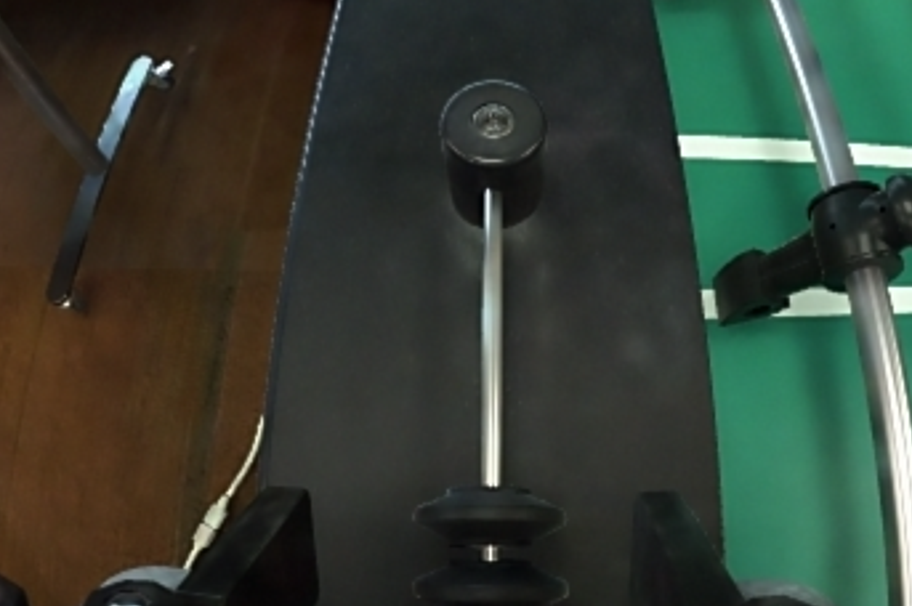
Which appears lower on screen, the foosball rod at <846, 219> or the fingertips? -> The fingertips are lower in the picture.
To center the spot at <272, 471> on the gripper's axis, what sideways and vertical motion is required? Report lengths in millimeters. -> The gripper should go 53mm to the left and 11mm down.
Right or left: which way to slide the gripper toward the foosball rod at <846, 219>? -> Confirmed: right.
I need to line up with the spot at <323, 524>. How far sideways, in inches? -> Should be 1.5in to the left.
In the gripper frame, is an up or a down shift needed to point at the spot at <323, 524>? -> In the gripper's frame, the vertical direction toward the spot at <323, 524> is down.
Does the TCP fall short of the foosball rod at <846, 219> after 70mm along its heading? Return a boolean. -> True
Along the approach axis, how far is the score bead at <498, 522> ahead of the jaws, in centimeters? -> About 1.4cm, forward only.
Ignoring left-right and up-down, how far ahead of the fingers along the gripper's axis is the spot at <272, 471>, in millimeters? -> Still 49mm.
